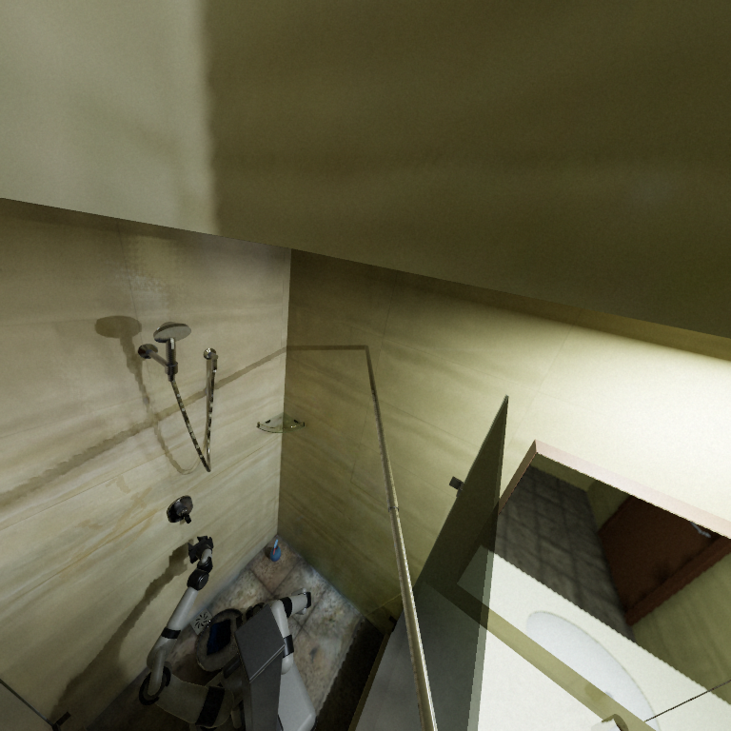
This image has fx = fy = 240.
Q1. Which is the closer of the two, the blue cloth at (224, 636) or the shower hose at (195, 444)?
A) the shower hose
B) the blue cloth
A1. A)

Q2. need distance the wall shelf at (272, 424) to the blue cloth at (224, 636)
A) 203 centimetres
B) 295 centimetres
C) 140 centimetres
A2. C)

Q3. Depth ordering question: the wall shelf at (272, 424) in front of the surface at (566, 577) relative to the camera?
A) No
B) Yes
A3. A)

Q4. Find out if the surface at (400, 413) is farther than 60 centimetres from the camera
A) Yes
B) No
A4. A)

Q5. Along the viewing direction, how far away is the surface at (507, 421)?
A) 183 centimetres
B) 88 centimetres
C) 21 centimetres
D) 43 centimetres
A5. B)

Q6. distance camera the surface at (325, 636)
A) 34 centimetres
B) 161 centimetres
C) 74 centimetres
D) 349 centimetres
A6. B)

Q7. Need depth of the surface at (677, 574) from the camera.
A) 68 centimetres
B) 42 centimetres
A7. A)

